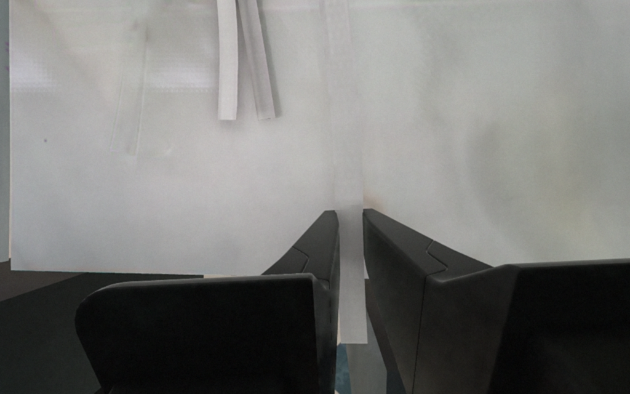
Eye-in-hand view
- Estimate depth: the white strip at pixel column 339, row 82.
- approximately 100 mm
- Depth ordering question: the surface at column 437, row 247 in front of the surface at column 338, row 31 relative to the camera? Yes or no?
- yes
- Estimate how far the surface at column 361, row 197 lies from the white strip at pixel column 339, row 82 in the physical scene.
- approximately 37 mm
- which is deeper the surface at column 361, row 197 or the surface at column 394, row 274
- the surface at column 361, row 197
